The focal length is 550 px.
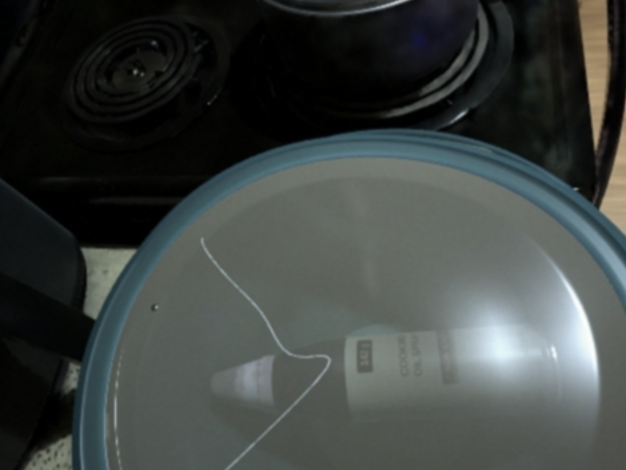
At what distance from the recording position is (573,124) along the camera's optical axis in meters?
0.414

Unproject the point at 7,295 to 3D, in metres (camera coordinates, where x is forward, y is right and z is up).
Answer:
(0.338, -0.190, -0.038)

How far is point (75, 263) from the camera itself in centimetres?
48.4

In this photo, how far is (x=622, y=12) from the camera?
550 millimetres

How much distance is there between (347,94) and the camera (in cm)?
47.1

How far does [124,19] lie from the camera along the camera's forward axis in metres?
0.618

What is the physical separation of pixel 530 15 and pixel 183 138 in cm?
32.8

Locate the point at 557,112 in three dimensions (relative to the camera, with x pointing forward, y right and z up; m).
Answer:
(0.428, 0.188, 0.094)

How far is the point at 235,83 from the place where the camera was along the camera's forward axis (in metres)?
0.527

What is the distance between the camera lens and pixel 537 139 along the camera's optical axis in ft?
1.391

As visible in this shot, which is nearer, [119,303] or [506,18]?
[119,303]

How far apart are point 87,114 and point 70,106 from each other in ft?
0.090

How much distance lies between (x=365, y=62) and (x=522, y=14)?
0.553ft

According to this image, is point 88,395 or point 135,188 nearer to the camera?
point 88,395

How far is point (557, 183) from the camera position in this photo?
303mm

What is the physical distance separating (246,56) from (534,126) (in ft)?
0.913
